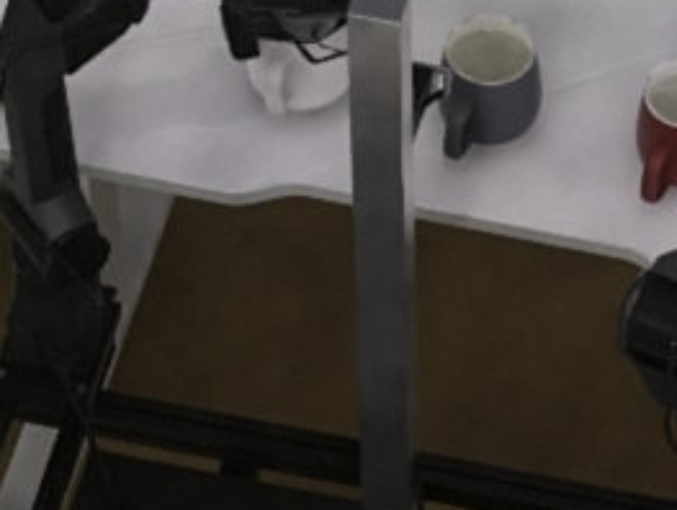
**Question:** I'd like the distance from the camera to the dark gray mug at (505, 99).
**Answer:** 4.74 m

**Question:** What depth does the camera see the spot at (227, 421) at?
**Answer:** 4.70 m

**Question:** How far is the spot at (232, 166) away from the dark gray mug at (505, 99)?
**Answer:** 0.25 m

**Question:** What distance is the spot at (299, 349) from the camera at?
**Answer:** 5.60 m

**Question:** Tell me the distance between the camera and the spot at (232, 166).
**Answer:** 4.79 m

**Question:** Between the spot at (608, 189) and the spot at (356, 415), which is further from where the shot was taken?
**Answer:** the spot at (356, 415)

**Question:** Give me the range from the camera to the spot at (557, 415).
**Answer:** 5.54 m

